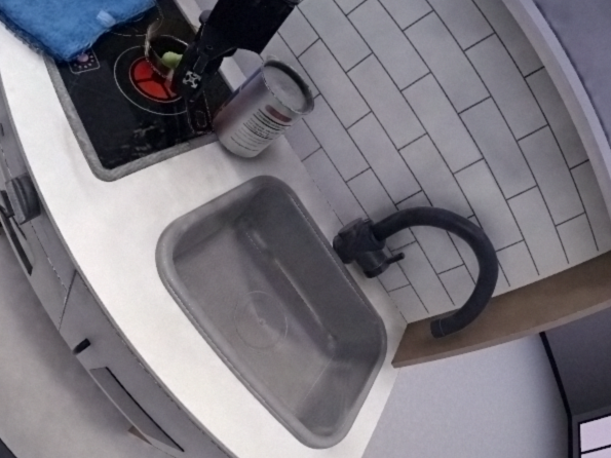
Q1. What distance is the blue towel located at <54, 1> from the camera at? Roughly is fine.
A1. 20 cm

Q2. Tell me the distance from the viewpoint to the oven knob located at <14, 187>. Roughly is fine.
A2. 20 cm

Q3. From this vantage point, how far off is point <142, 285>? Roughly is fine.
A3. 21 cm

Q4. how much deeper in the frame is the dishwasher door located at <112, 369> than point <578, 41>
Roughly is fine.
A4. 15 cm

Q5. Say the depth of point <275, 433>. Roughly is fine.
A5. 23 cm

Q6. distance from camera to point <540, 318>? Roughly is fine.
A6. 26 cm

